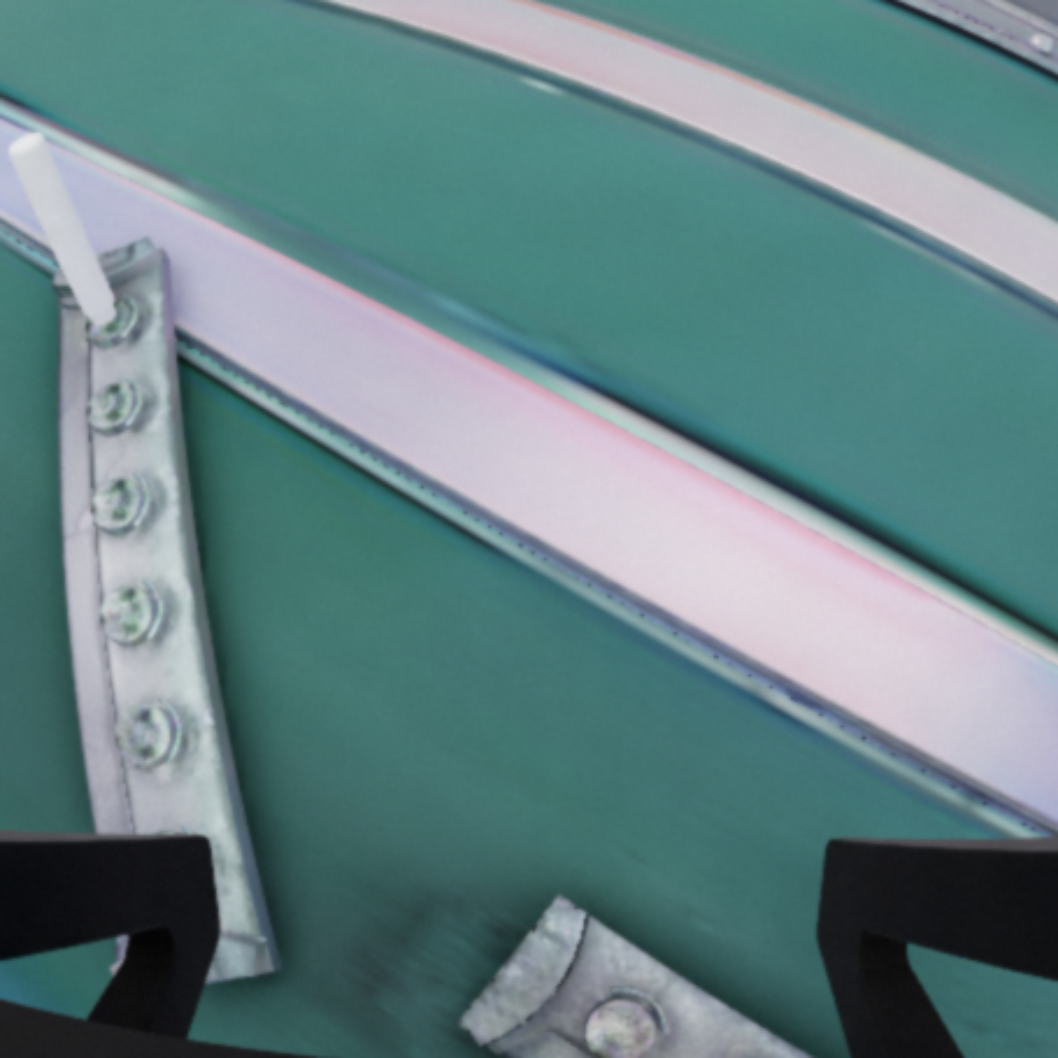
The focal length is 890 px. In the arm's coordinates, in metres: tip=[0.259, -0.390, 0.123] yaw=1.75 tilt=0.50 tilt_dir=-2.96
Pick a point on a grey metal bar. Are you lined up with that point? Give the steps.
Grey metal bar: pixel (136, 554)
Going straight down, the gripper lands at: (527, 904)
Error right in the image ≈ -0.103 m
Error up in the image ≈ 0.083 m
Image right, in the arm's axes = (cos(yaw), sin(yaw)) = (cos(1.75), sin(1.75)) = (-0.178, 0.984)
Image up, in the arm's axes = (-sin(yaw), cos(yaw)) = (-0.984, -0.178)
Move = error right × image right + error up × image up = -0.103 × (-0.178, 0.984) + 0.083 × (-0.984, -0.178) = (-0.063, -0.116) m
Goal = tip + move = (0.259, -0.390) + (-0.063, -0.116) = (0.196, -0.506) m
Distance to move = √((-0.063)² + (-0.116)²) = 0.132 m
Lined up (within 0.02 m)? 0.132 ≥ 0.02, so no
